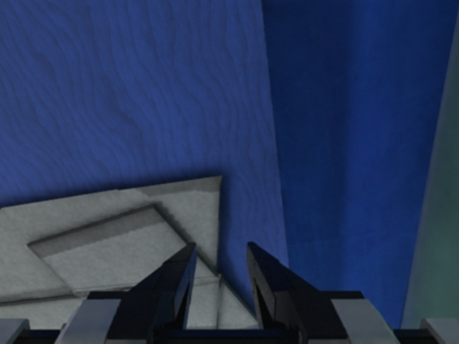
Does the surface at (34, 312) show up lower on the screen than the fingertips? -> yes
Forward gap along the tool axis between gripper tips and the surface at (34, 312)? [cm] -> 7.1
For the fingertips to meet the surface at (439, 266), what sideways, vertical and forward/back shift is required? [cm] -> right 14.5; down 2.4; forward 2.8
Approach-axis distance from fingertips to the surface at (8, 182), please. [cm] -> 3.1
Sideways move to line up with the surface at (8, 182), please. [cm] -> left 13.2
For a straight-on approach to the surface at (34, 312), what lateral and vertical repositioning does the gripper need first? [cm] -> left 15.7; down 9.6
